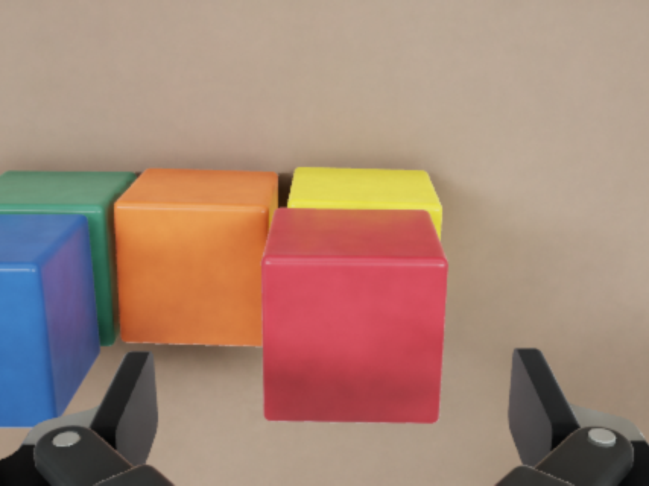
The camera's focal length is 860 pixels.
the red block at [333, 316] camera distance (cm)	23
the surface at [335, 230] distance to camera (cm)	25
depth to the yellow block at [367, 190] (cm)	29
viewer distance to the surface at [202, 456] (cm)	36
